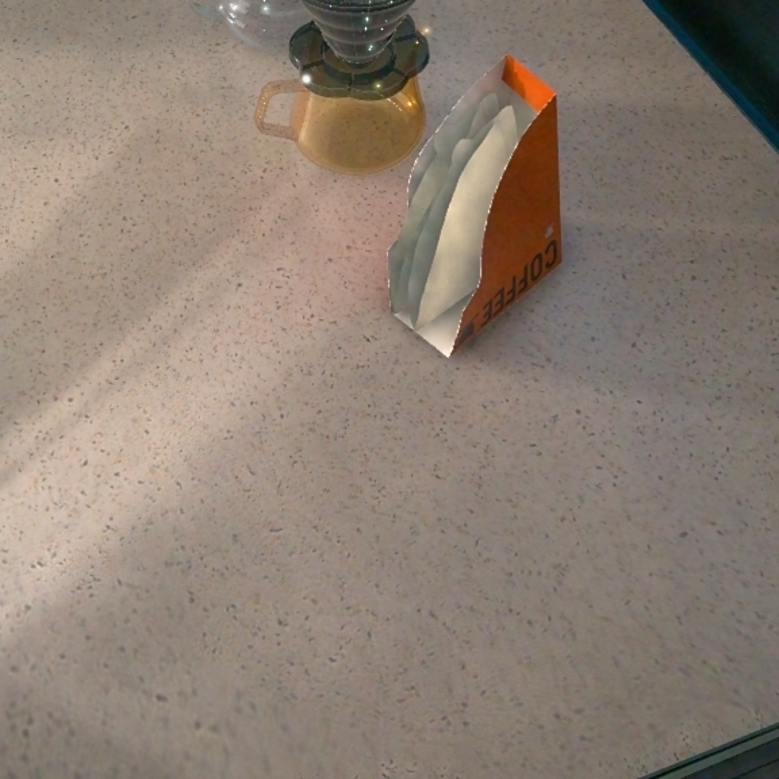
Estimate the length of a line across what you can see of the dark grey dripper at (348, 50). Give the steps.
Physical span ≈ 9.7 cm
Edge pixels: (288, 50), (428, 50)
Span in pixels = 428 - 288 = 140 px
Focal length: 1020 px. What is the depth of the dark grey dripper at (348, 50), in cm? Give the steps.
Distance = focal length × physical span / span in pixels = 1020 × 9.7 / 140 = 70.7 cm
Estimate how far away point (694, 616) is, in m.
0.57
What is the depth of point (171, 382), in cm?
68.1
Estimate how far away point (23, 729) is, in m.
0.56
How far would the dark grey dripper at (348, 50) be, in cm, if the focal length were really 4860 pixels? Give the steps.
Distance = focal length × physical span / span in pixels = 4860 × 9.7 / 140 = 336.7 cm
